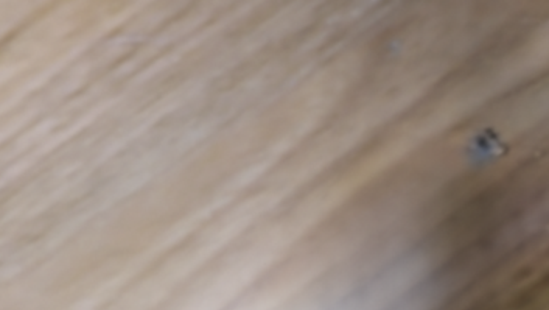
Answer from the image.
- What's the distance from my viewpoint to the spot at <204, 80>, in centimetres? Just the number.
= 18.5
- What's the camera's distance to the spot at <512, 211>, in centimetres? Just the number.
= 17.8
- Range to the spot at <442, 108>, in centimetres? Just the number.
= 18.0
- How far does the spot at <442, 108> sit from the spot at <137, 31>, in centimetres? Just the number.
= 7.3
